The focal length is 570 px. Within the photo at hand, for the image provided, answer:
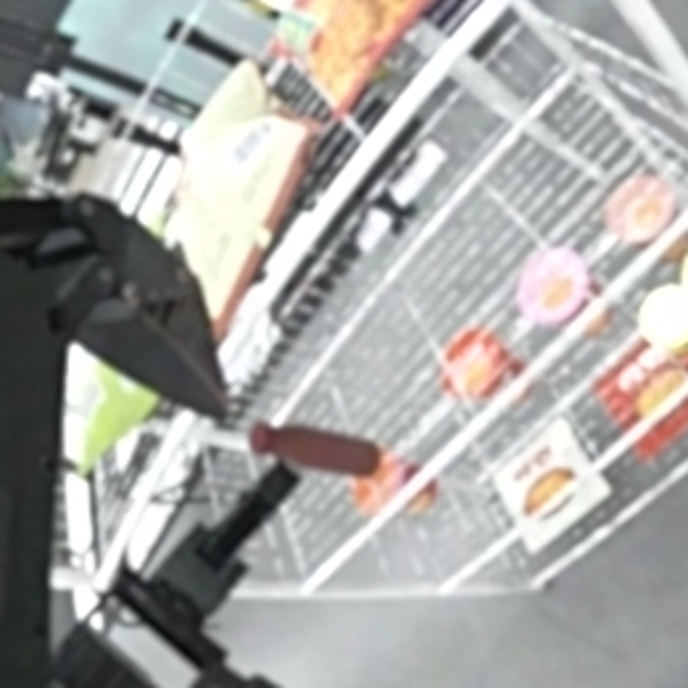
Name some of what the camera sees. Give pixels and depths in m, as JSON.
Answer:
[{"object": "red snack bag", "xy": [341, 11], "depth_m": 0.323}]

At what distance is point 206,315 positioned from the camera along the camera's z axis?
0.167 metres

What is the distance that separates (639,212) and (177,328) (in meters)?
0.659

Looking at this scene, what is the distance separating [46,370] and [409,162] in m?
1.805

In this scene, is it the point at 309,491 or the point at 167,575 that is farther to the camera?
the point at 309,491

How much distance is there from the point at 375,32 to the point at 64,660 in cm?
41.9

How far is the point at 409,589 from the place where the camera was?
79.4 cm

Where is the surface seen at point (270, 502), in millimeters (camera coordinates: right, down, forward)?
(-58, 118, 423)

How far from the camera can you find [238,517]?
404 mm

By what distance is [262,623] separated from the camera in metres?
1.756

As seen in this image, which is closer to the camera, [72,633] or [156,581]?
[72,633]

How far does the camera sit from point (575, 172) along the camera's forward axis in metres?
1.263

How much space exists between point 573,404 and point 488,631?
0.522m

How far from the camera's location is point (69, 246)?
0.123 meters

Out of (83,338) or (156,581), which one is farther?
(156,581)

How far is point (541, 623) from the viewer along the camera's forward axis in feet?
3.277

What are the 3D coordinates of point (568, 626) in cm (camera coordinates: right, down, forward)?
(43.0, 54.0, 95.2)

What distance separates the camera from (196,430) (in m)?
0.797
